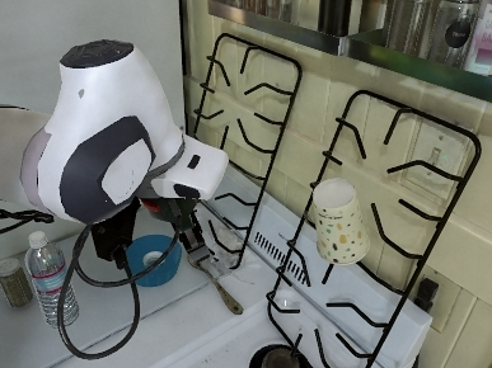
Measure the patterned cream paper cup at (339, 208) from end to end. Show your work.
Real span ~ 12.9 cm
Endpoints: (337, 177), (344, 264)
Apparent span = sqrt((344 - 337)**2 + (264 - 177)**2) = 87 px
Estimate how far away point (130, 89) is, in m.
0.390
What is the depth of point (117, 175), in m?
0.376
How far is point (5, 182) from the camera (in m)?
0.376
